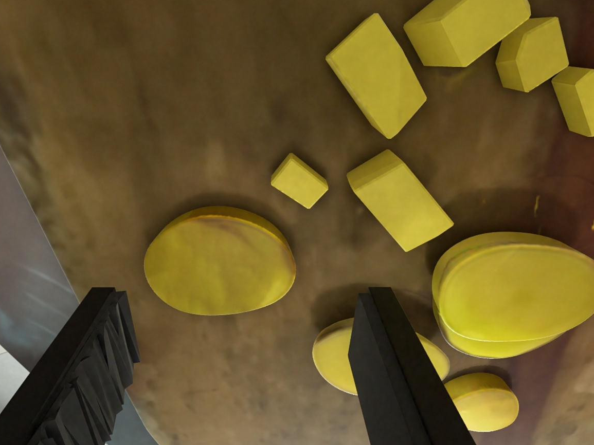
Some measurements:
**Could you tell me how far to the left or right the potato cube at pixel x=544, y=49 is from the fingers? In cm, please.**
right 8.0 cm

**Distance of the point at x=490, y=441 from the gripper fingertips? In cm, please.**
19.7 cm

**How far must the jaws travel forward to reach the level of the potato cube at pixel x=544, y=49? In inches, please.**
0.9 in

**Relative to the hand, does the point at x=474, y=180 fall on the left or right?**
right

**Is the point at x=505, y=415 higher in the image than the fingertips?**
no

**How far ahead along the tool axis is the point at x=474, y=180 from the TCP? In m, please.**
0.035 m

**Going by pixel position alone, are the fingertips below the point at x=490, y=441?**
no

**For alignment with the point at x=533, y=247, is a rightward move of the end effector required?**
yes

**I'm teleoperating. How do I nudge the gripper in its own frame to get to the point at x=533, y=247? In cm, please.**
right 9.1 cm, up 1.9 cm and forward 1.4 cm

